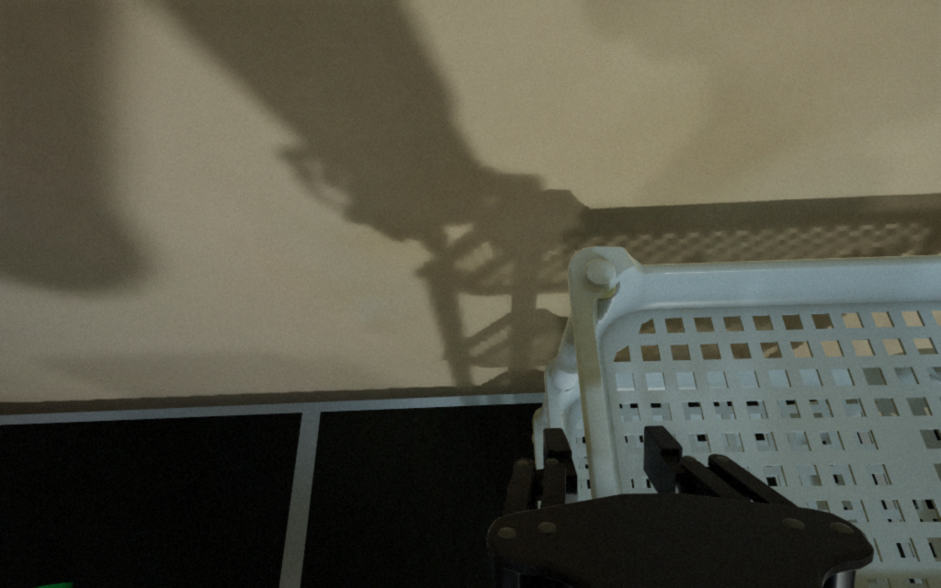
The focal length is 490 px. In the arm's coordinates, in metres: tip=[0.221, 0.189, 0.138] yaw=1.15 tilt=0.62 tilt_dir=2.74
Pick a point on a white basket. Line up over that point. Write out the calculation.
White basket: at (661, 299)
Going straight down, the gripper lands at: (564, 486)
Error right in the image ~ 0.043 m
Error up in the image ~ 0.075 m
Image right, in the arm's axes = (cos(yaw), sin(yaw)) = (cos(1.15), sin(1.15)) = (0.408, 0.913)
Image up, in the arm's axes = (-sin(yaw), cos(yaw)) = (-0.913, 0.408)
Move = error right * image right + error up * image up = 0.043 * (0.408, 0.913) + 0.075 * (-0.913, 0.408) = (-0.051, 0.070) m
New position = tip + move = (0.221, 0.189) + (-0.051, 0.070) = (0.170, 0.259) m
Distance to move = sqrt((-0.051)**2 + 0.070**2) = 0.087 m
Lined up already (within 0.02 m)? 0.087 >= 0.02, so no
